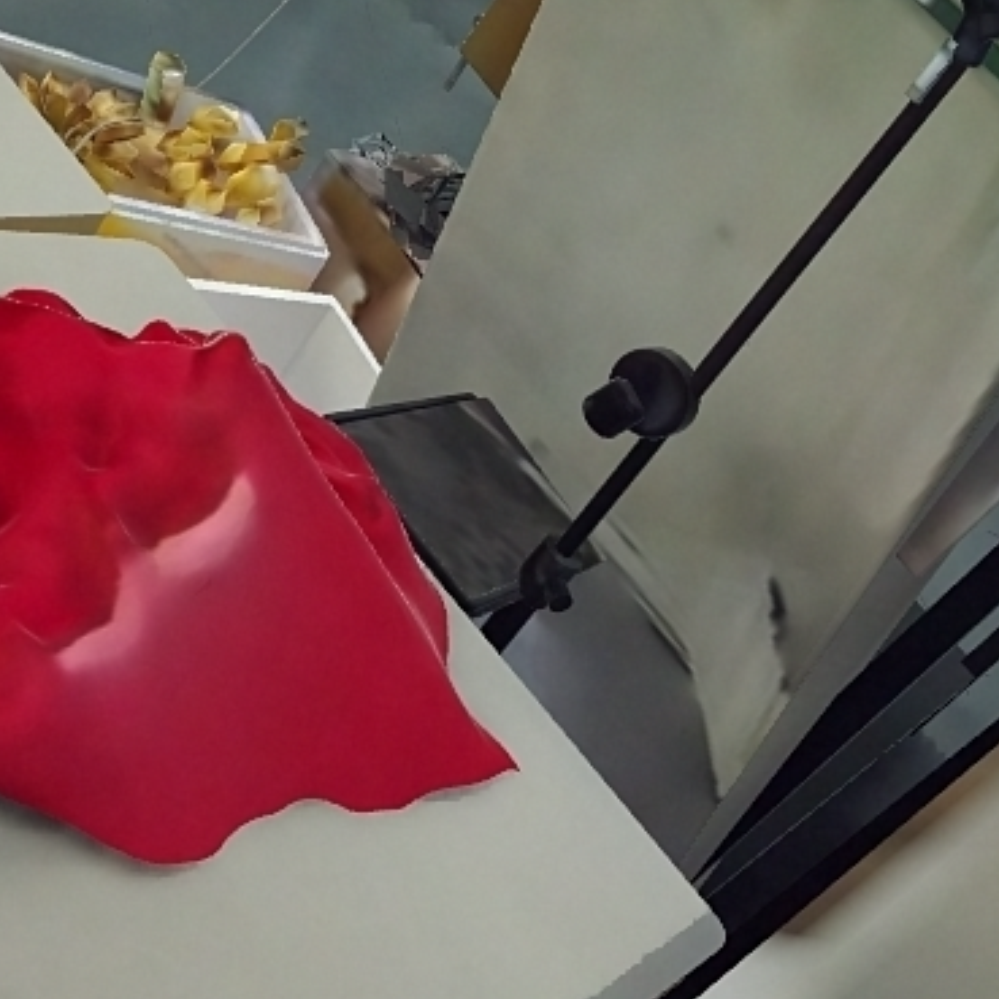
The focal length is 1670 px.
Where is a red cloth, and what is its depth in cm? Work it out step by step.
Pixel: (28, 483)
Edges: (140, 859), (250, 346)
Apparent size = sqrt((250 - 140)^2 + (859 - 346)^2) = 525 px
True size ≈ 18.5 cm
Depth = focal length * true size / apparent size = 1670 * 18.5 / 525 = 58.8 cm
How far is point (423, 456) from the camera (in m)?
1.15
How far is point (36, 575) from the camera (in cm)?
52.5
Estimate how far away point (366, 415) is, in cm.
113.8
